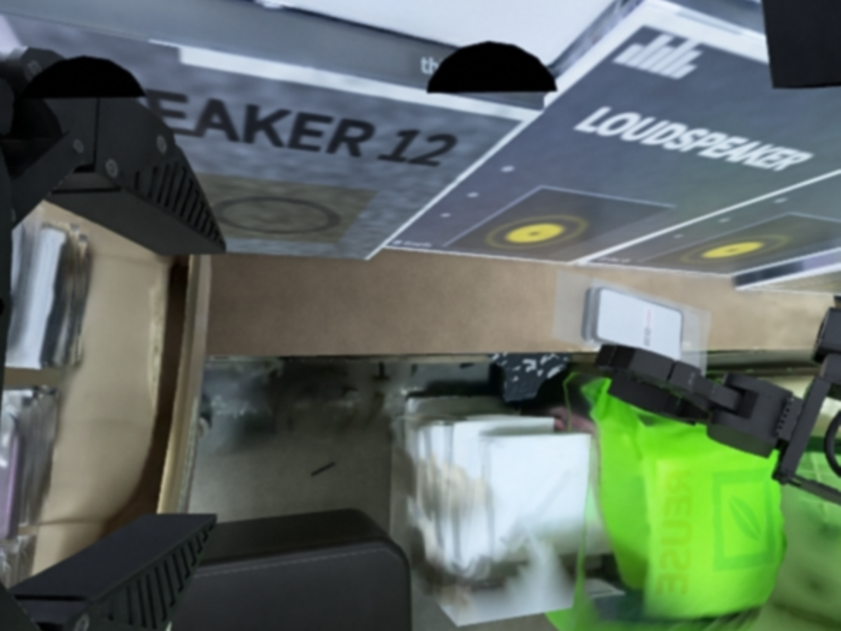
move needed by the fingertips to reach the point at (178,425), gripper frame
Left by 4.9 cm, down by 2.7 cm, forward by 6.9 cm
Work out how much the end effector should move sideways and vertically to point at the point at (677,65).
Right by 23.0 cm, up by 16.7 cm
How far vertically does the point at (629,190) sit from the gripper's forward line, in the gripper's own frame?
Up by 16.3 cm
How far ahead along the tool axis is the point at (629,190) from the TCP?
21.5 cm
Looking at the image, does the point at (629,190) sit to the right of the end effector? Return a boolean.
True
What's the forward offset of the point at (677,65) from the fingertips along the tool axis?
4.7 cm
